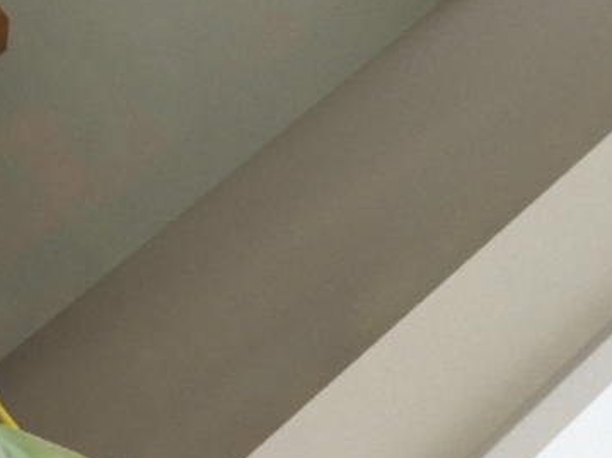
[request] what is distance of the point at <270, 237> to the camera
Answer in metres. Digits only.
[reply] 2.05
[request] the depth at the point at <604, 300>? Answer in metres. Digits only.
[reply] 1.25
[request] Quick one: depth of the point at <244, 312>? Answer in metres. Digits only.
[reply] 1.67
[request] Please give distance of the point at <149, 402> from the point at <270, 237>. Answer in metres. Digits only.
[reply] 0.56
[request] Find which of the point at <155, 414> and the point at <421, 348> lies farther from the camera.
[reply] point at <155, 414>
